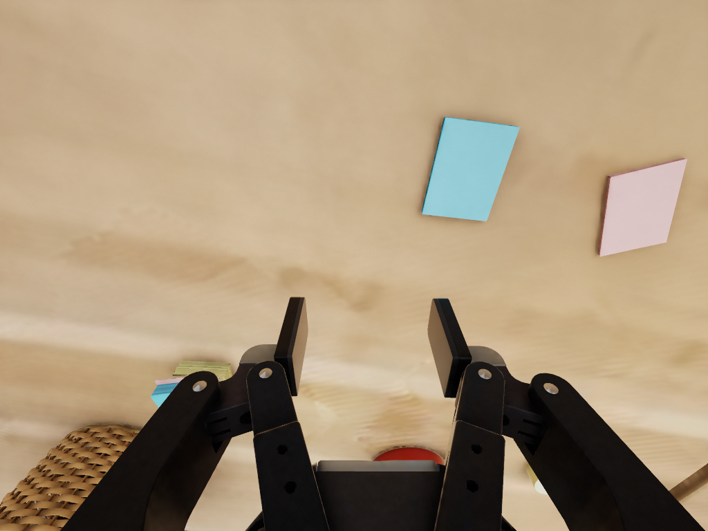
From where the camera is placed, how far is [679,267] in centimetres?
21.1

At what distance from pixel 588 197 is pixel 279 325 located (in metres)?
0.21

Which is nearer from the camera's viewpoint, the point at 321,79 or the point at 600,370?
the point at 321,79

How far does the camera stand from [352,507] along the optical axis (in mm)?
74

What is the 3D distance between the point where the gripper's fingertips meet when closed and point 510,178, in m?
0.11

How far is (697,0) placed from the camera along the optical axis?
0.464ft

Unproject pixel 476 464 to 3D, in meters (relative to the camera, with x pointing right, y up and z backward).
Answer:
(0.028, -0.046, -0.075)

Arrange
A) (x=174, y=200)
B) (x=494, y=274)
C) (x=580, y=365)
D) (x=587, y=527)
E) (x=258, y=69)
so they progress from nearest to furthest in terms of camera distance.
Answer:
(x=587, y=527) < (x=258, y=69) < (x=174, y=200) < (x=494, y=274) < (x=580, y=365)

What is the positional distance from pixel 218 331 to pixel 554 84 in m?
0.25

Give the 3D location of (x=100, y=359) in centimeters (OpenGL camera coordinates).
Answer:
(-19.6, -7.3, -25.3)

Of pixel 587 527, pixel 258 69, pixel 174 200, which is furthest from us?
pixel 174 200

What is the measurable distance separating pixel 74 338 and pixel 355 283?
0.21 meters

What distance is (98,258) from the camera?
0.21 m

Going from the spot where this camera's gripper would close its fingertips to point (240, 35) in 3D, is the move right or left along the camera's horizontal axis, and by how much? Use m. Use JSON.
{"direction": "left", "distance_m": 0.058}

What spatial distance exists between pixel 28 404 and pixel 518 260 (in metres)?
0.41

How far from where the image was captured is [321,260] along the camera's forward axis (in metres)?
0.21

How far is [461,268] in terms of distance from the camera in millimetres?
211

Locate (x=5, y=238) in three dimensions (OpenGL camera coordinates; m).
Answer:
(-0.212, 0.017, -0.199)

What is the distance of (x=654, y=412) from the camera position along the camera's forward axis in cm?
28.9

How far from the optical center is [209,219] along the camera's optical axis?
19.3 centimetres

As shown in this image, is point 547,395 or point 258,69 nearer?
point 547,395

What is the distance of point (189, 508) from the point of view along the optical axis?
0.09 metres

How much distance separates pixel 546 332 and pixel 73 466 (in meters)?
0.37

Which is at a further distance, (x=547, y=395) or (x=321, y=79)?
(x=321, y=79)

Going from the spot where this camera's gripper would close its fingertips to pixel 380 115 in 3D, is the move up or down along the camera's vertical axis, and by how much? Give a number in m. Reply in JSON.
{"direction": "up", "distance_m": 0.095}

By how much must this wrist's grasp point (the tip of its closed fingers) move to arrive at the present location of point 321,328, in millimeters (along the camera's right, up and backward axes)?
(-31, -26, -85)

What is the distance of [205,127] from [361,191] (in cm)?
8.7
